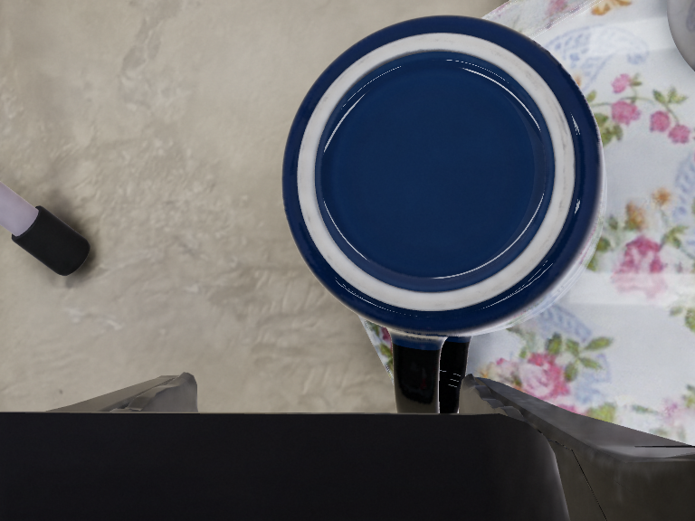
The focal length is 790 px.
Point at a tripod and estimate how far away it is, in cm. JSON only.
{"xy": [25, 229], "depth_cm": 30.6}
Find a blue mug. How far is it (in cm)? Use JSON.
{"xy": [405, 158], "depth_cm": 20.3}
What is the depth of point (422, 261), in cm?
20.0
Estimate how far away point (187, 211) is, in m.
0.315
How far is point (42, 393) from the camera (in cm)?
33.0
